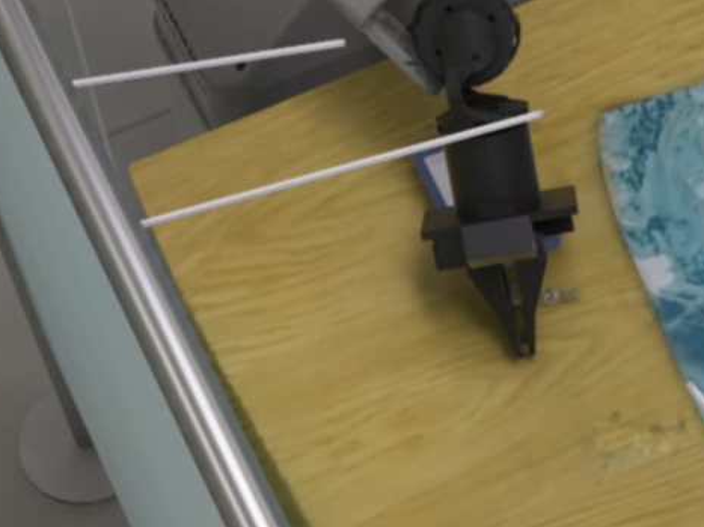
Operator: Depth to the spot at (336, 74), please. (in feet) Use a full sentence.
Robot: From the lens, the spot at (336, 74) is about 6.8 feet away.
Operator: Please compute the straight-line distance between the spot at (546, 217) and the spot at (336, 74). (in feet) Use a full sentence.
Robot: The 3D distance between the spot at (546, 217) and the spot at (336, 74) comes to 2.4 feet.
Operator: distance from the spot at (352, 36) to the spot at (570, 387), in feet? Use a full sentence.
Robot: A string stretched from the spot at (352, 36) to the spot at (570, 387) would measure 2.3 feet.
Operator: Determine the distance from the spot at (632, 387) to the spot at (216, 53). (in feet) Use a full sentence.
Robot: The 3D distance between the spot at (632, 387) and the spot at (216, 53) comes to 2.5 feet.
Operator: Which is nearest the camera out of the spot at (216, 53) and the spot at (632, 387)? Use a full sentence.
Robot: Of the spot at (216, 53) and the spot at (632, 387), the camera is closer to the spot at (632, 387).
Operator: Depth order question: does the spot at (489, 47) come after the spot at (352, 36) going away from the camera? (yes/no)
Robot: no
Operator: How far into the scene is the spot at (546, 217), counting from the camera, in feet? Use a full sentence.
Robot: The estimated depth of the spot at (546, 217) from the camera is 4.6 feet.
